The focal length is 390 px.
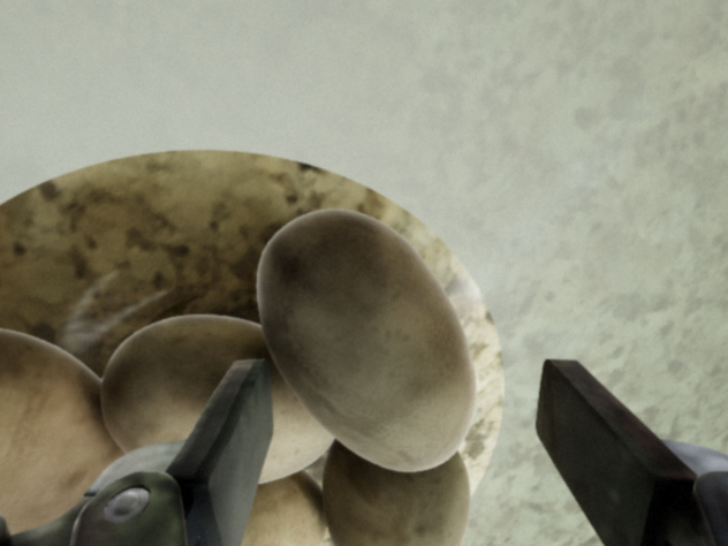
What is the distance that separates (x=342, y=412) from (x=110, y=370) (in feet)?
0.215

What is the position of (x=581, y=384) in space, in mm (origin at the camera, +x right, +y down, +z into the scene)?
(45, 23, 80)

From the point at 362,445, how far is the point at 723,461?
2.75 inches

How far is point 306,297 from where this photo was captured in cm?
8.4

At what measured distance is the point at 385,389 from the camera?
0.290 feet

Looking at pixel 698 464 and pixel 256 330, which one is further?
pixel 256 330

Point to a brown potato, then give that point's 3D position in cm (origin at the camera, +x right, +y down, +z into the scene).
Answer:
(315, 298), at (-1.1, 0.6, 8.4)

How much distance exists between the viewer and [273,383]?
0.111 m

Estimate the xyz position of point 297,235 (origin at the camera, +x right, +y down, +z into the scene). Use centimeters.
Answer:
(-1.5, -0.9, 9.0)

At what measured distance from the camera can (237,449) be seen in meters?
0.070

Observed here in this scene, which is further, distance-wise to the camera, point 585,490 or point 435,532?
point 435,532

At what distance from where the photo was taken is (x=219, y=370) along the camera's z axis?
10.5 cm

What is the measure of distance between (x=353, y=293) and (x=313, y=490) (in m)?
0.100

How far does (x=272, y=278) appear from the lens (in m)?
0.089

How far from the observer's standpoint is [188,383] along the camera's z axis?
0.101 meters

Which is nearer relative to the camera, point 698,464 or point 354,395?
point 698,464

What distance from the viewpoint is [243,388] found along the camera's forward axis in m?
0.079
